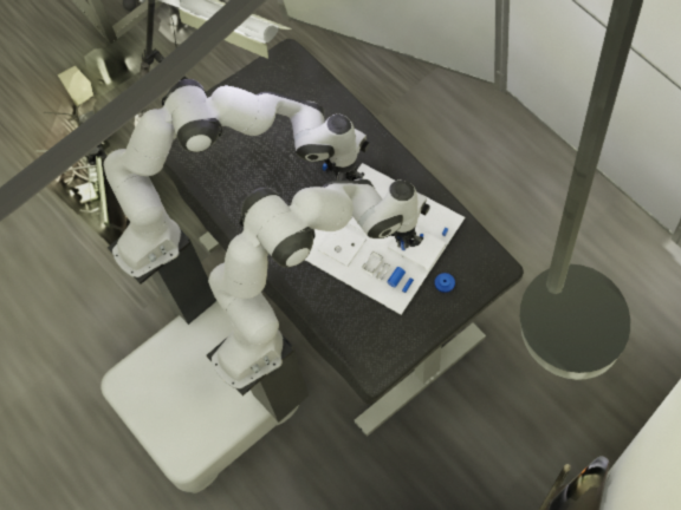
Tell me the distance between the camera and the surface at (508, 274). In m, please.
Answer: That's 3.12 m.
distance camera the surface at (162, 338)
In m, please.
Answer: Depth: 3.67 m.
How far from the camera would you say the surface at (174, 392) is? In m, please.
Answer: The surface at (174, 392) sits about 3.58 m away.
